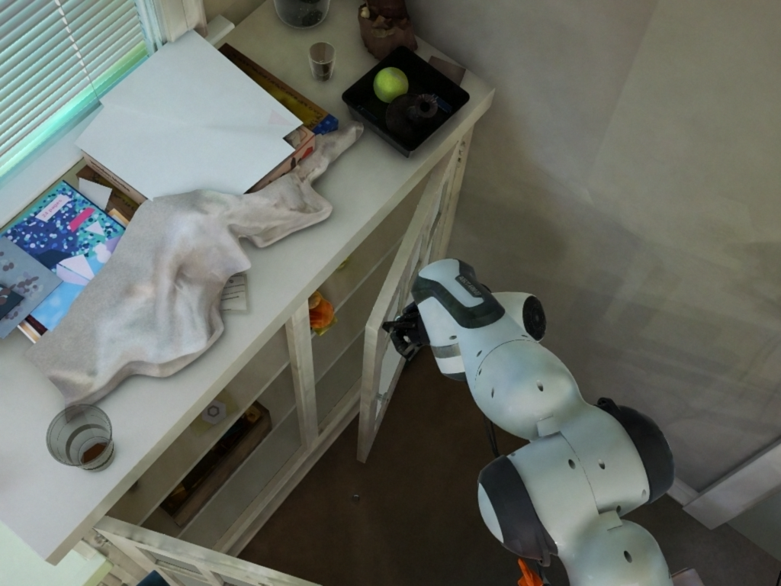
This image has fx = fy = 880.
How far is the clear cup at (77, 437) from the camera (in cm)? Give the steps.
Real span ≈ 9.1 cm
Edge pixels: (45, 437), (112, 437)
Span in pixels = 112 - 45 = 67 px
Depth = focal length * real span / span in pixels = 880 * 9.1 / 67 = 119.5 cm
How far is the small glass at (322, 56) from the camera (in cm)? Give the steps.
Real span ≈ 7.3 cm
Edge pixels: (322, 41), (322, 81)
Span in pixels = 81 - 41 = 40 px
Depth = focal length * real span / span in pixels = 880 * 7.3 / 40 = 160.6 cm
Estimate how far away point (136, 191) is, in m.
1.411
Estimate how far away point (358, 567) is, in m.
2.326
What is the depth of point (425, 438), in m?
2.489
